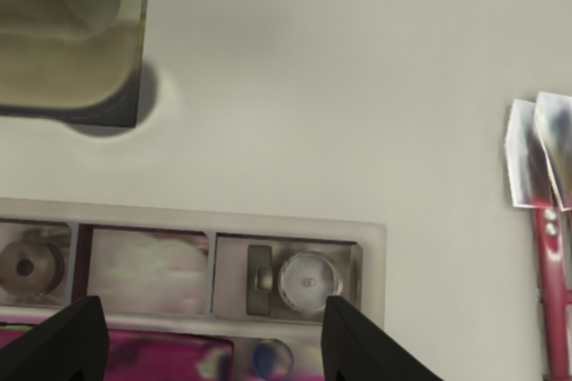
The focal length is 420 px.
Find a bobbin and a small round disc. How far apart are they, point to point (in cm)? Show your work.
Bobbin: pixel (15, 269), depth ≈ 14.6 cm
Small round disc: pixel (280, 359), depth ≈ 14.5 cm
Gap across the image ≈ 9.6 cm
Depth gap = 14.6 - 14.5 = 0.1 cm
Straight-line distance = sqrt(gap across the image^2 + depth gap^2) = sqrt(9.6^2 + 0.1^2) = 9.6 cm
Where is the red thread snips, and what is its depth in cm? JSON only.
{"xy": [539, 151], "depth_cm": 14.3}
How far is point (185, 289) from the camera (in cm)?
15.6
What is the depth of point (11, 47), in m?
0.147
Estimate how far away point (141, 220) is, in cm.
14.3
